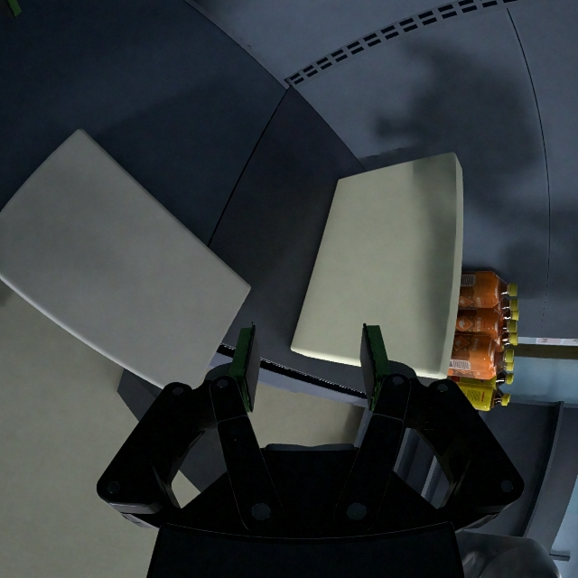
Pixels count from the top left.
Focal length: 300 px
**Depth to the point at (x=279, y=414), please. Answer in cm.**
175 cm

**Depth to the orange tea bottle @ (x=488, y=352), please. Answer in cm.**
58 cm

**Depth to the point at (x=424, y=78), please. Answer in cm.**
28 cm

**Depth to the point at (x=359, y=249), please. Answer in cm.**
34 cm

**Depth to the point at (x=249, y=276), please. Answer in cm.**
32 cm

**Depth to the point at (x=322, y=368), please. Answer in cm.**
40 cm

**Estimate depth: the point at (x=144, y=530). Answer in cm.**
107 cm

